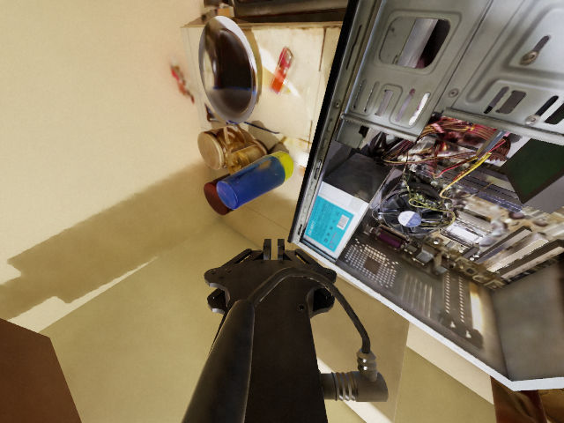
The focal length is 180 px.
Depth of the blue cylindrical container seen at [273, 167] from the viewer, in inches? Roughly 16.6 inches
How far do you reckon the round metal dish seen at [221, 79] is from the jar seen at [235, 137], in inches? Roughly 5.9 inches
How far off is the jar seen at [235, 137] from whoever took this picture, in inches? Roughly 20.7 inches
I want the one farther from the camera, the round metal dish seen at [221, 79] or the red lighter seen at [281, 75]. The round metal dish
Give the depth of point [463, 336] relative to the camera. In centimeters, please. Roughly 26.9 centimeters
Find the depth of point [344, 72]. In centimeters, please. Roughly 17.4 centimeters
